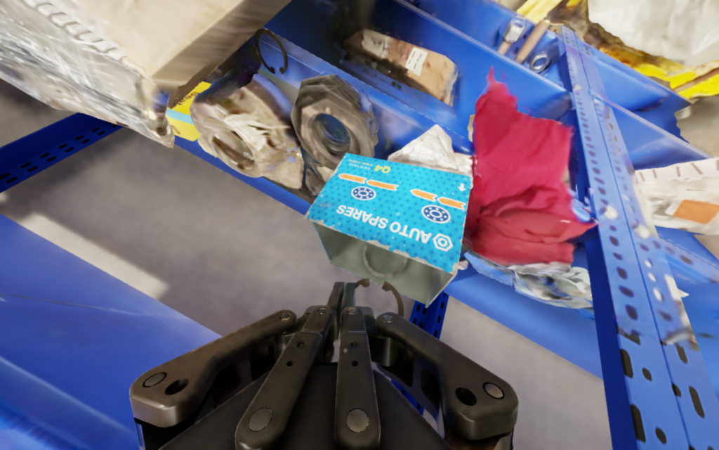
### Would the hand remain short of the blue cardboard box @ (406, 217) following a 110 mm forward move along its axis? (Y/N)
N.

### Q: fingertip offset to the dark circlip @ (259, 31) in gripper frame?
Left: 111 mm / up: 262 mm / forward: 128 mm.

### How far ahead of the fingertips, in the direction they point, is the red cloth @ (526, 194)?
Approximately 101 mm.

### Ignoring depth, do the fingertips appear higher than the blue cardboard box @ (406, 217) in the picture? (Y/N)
N.

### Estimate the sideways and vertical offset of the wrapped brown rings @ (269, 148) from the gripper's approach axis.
Left: 121 mm / up: 137 mm.

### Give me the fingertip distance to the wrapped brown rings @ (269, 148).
Approximately 240 mm.

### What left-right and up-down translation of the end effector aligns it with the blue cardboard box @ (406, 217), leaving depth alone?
Right: 54 mm / up: 52 mm.

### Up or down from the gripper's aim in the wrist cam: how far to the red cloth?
Up: 73 mm.

